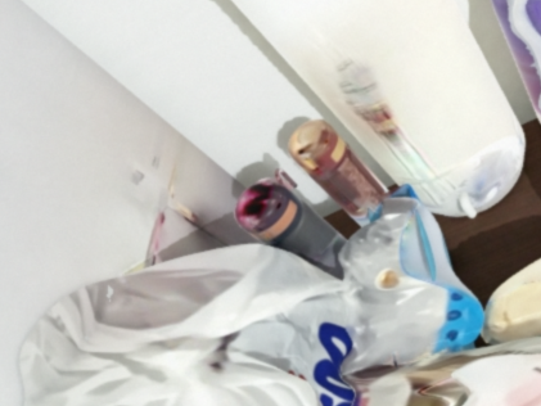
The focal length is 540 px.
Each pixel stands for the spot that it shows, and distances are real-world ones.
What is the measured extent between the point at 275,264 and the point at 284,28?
0.263 metres

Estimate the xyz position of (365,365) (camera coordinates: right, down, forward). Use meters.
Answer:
(0.113, 0.182, 0.628)

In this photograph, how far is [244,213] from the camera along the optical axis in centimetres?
69.0

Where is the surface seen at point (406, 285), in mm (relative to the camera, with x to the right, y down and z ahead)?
(166, 98, 641)

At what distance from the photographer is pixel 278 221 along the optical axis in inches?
26.78

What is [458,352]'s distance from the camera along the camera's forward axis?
22.37 inches

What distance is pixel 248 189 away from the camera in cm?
71.2

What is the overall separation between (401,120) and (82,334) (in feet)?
1.342

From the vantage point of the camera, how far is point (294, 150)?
692 millimetres

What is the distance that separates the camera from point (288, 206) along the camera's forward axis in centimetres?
68.4

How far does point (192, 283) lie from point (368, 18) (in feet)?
1.143

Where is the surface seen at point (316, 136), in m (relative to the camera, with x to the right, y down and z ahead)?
(0.062, -0.085, 0.679)

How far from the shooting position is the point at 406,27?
1.787ft

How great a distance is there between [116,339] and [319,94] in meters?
0.339

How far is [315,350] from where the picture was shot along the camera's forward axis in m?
0.599

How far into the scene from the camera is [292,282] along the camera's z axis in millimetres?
641
